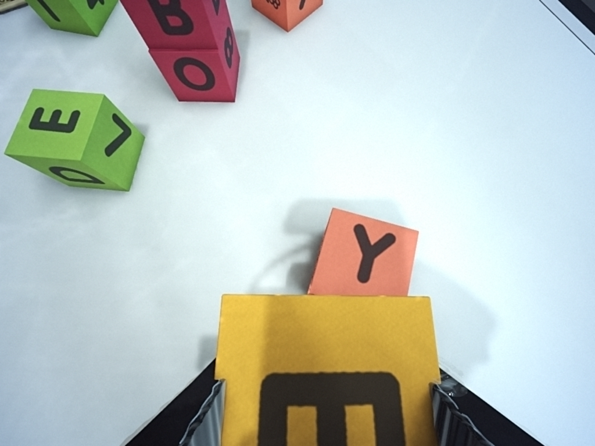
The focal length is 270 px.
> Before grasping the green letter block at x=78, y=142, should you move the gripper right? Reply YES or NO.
NO.
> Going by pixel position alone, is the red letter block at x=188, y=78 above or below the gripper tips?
Above.
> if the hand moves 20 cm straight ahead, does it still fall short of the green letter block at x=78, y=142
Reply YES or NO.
NO.
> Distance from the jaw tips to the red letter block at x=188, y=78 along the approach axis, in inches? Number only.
6.7
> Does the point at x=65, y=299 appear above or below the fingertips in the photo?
Above.
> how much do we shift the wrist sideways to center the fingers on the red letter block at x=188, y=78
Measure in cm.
left: 9.1
